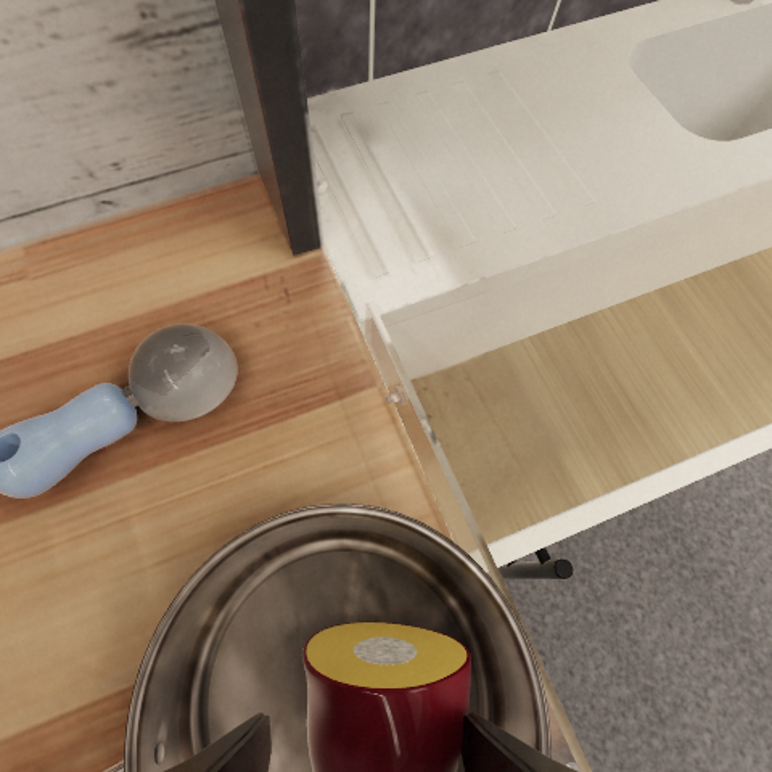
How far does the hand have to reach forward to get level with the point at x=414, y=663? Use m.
0.007 metres

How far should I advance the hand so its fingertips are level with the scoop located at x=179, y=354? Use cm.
6.9 centimetres

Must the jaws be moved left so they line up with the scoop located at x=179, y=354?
yes

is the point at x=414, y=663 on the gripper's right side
yes

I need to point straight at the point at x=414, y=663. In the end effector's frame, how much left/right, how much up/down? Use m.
right by 0.011 metres and up by 0.012 metres

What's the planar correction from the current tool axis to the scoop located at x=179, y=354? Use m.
left by 0.059 metres and up by 0.071 metres

